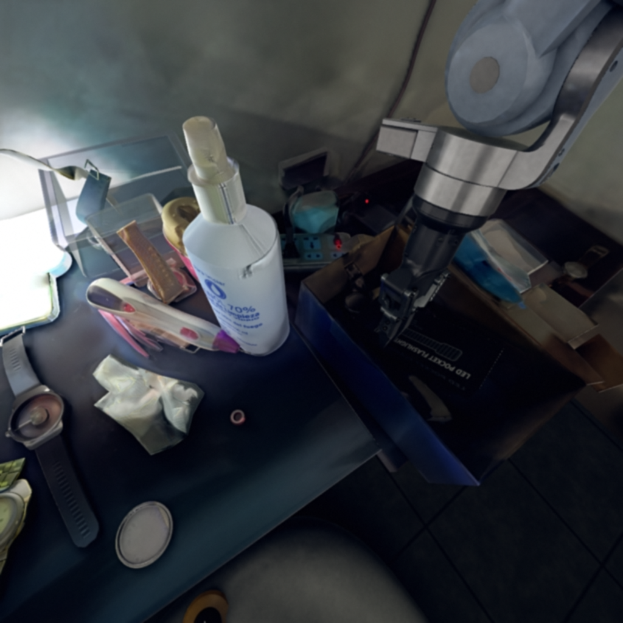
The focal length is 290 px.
1. What's the camera depth reading for the spot at column 351, row 230?
It's 0.634 metres away.
2. The white alcohol bottle @ column 243, row 250 — depth?
The camera is 0.200 metres from the white alcohol bottle @ column 243, row 250.
3. Please compare the twisted strap @ column 80, row 173 and the crumpled white tissue @ column 129, row 403 and say which is nearer to the camera.
The closer one is the crumpled white tissue.
4. Please tell me the depth of the dark grey watch @ column 45, row 425 as seen from the camera.
Around 0.276 metres.
5. From the camera, how far is the spot at column 8, row 314?
Looks like 0.320 metres.
6. Between the white alcohol bottle @ column 243, row 250 and the twisted strap @ column 80, row 173, how far is it?
Roughly 0.335 metres in a straight line.
7. Tell me the distance between the camera and the spot at column 556, row 516.
Roughly 0.780 metres from the viewpoint.
